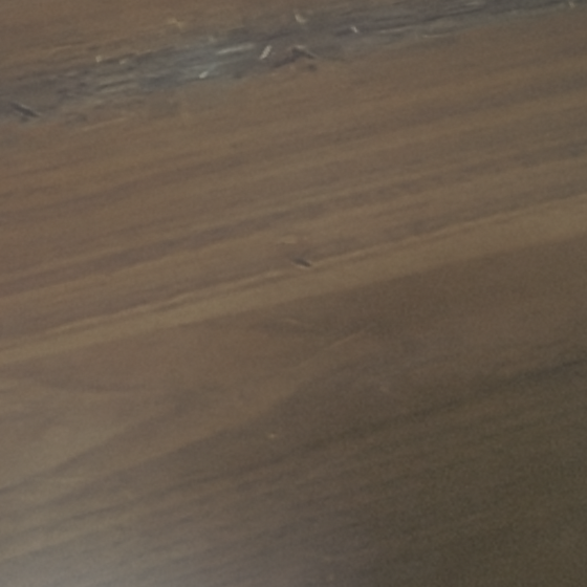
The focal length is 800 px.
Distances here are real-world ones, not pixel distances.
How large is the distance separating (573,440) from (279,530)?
0.09m

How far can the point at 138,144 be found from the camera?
0.784 ft

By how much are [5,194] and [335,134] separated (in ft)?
0.33

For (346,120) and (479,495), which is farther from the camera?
(346,120)

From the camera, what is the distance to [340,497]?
0.695 feet

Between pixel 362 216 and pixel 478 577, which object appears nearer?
pixel 478 577

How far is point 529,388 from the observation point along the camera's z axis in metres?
0.23

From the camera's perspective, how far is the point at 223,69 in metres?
0.25

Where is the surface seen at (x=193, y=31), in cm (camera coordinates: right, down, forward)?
(-3.2, -8.2, 25.3)

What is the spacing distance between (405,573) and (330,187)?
111 mm

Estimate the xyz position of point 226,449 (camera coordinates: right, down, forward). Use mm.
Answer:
(-18, 42, 213)

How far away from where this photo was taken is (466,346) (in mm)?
229

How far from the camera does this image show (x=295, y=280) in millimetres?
230

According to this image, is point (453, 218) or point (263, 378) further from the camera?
point (453, 218)

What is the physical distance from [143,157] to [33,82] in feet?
0.14

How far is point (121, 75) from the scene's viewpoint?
0.806 feet

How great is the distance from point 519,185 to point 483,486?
0.09 m

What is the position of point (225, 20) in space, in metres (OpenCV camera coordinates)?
(-0.022, -0.087, 0.255)

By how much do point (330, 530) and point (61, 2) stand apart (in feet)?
0.59

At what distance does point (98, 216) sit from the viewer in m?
0.23

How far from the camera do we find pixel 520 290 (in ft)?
0.77
